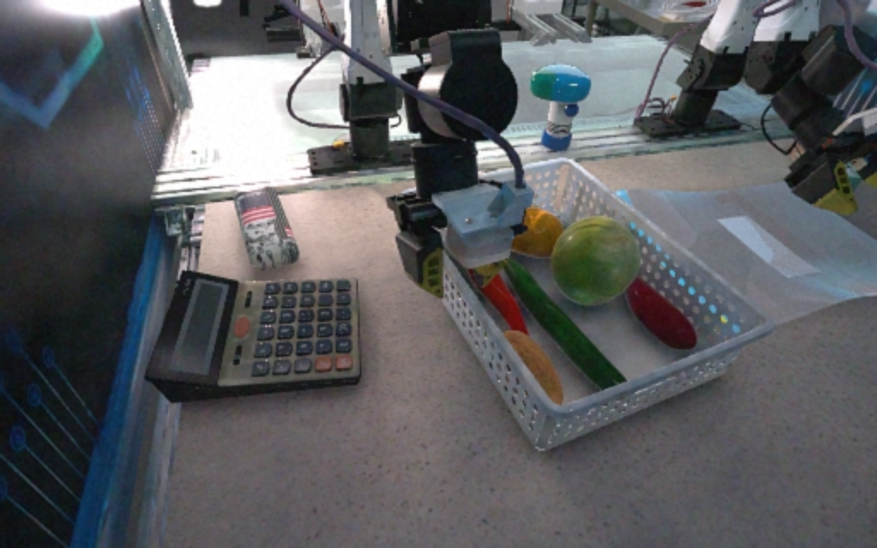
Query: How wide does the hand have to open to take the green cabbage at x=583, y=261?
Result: around 3.9 in
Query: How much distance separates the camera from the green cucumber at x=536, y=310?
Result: around 21.3 in
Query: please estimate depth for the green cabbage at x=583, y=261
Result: around 20.9 in
